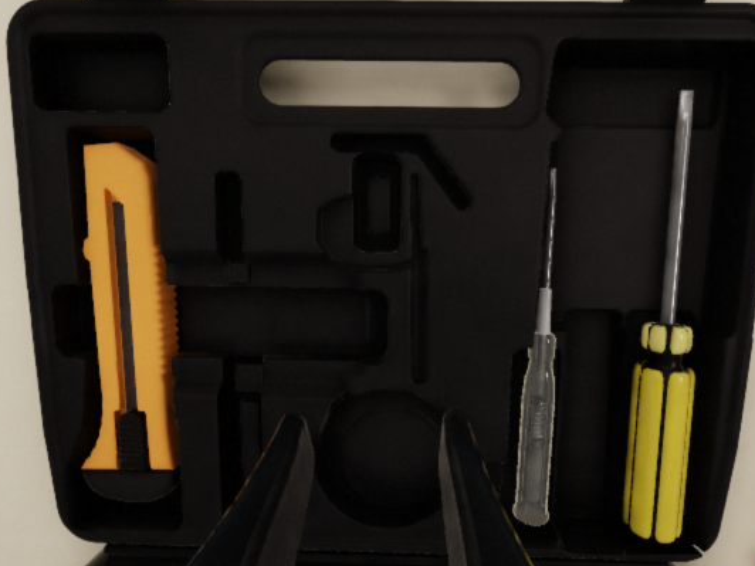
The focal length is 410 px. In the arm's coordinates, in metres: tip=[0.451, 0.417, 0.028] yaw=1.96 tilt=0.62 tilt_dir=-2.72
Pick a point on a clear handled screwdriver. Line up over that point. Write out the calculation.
Clear handled screwdriver: pixel (531, 460)
Spot straight below the gripper: (389, 384)
Offset right in the picture ≈ 0.056 m
Offset up in the picture ≈ -0.030 m
Picture right, in the arm's axes = (cos(yaw), sin(yaw)) = (cos(1.96), sin(1.96)) = (-0.379, 0.925)
Picture up, in the arm's axes = (-sin(yaw), cos(yaw)) = (-0.925, -0.379)
Move = offset right * picture right + offset up * picture up = 0.056 * (-0.379, 0.925) + (-0.030) * (-0.925, -0.379) = (0.007, 0.063) m
New position = tip + move = (0.451, 0.417) + (0.007, 0.063) = (0.458, 0.480) m
Length of the move = sqrt(0.007^2 + 0.063^2) = 0.063 m
Lined up before moving (within 0.02 m)? 0.063 >= 0.02, so no
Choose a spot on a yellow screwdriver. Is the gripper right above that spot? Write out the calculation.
Yellow screwdriver: pixel (653, 441)
Spot straight below the gripper: (389, 384)
Offset right in the picture ≈ 0.105 m
Offset up in the picture ≈ -0.024 m
Picture right, in the arm's axes = (cos(yaw), sin(yaw)) = (cos(1.96), sin(1.96)) = (-0.379, 0.925)
Picture up, in the arm's axes = (-sin(yaw), cos(yaw)) = (-0.925, -0.379)
Move = offset right * picture right + offset up * picture up = 0.105 * (-0.379, 0.925) + (-0.024) * (-0.925, -0.379) = (-0.018, 0.106) m
New position = tip + move = (0.451, 0.417) + (-0.018, 0.106) = (0.433, 0.523) m
Length of the move = sqrt((-0.018)^2 + 0.106^2) = 0.108 m
Lined up (within 0.02 m)? 0.108 >= 0.02, so no
